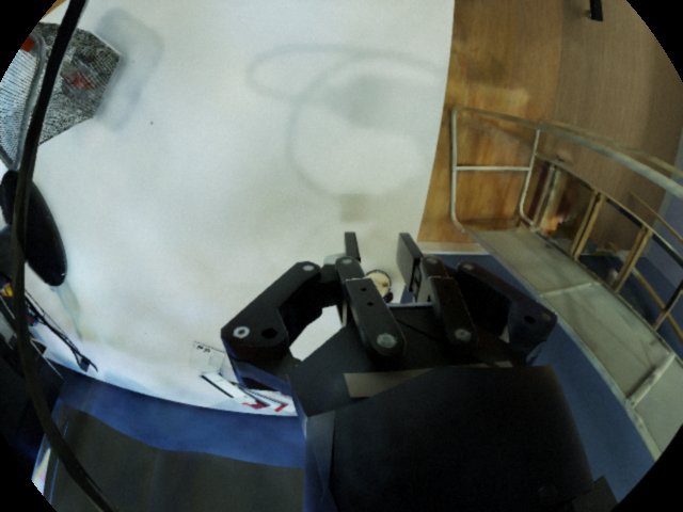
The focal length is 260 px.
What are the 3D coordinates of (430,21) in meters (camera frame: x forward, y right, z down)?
(0.142, 0.070, -0.185)

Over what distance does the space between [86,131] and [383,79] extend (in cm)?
29.3

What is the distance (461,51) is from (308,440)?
109.5cm

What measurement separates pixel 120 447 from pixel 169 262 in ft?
1.538

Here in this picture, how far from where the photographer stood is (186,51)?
0.141 meters

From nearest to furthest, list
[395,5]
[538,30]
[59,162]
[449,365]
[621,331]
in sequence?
[449,365]
[395,5]
[59,162]
[621,331]
[538,30]

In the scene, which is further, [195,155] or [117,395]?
[117,395]

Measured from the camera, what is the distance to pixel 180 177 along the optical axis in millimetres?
204

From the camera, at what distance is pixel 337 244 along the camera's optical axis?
25.8cm

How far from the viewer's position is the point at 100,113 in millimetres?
152

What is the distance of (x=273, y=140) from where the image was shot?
19.6 cm

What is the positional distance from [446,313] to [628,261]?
120.8cm

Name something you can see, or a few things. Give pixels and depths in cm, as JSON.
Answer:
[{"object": "furniture", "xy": [601, 334], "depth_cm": 43.2}, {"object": "black cables", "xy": [84, 365], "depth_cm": 38.1}, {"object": "white card", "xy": [222, 387], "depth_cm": 41.0}, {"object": "grey mesh pen holder", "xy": [108, 83], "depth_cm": 13.2}]

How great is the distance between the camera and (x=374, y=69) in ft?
0.550

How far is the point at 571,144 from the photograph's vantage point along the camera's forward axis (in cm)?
86.6

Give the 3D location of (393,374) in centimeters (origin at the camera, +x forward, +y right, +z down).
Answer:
(6.9, 1.5, 3.4)

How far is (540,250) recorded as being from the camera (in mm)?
844
